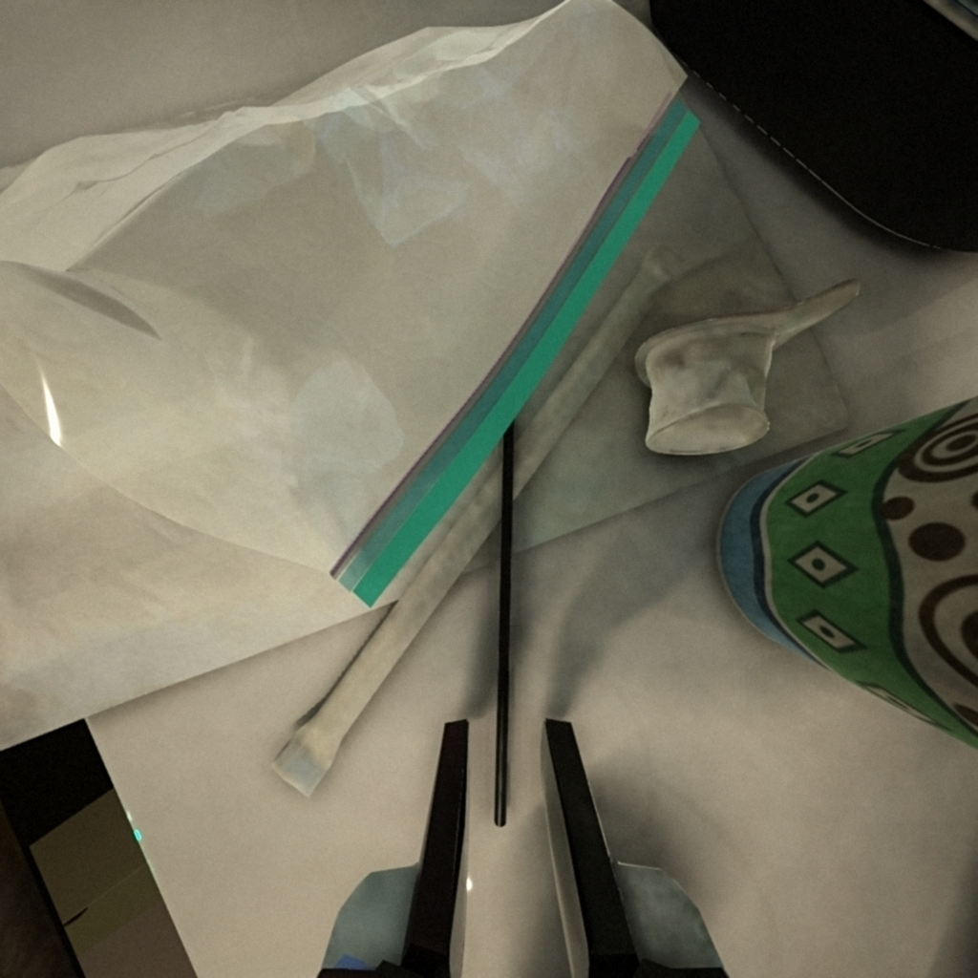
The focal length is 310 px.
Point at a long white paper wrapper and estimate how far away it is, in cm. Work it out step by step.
Pixel: (318, 755)
Edge pixels: (288, 782), (501, 502)
Apparent size = sqrt((501 - 288)**2 + (782 - 502)**2) = 352 px
Physical size ~ 9.8 cm
Distance from the camera = focal length * physical size / apparent size = 310 * 9.8 / 352 = 8.6 cm
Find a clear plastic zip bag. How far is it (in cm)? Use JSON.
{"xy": [395, 218], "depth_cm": 7.1}
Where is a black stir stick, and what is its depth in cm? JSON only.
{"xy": [507, 514], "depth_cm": 9.2}
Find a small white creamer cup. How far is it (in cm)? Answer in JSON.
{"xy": [691, 382], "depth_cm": 7.5}
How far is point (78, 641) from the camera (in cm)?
9.1
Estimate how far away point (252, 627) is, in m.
0.094
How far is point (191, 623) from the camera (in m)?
0.094
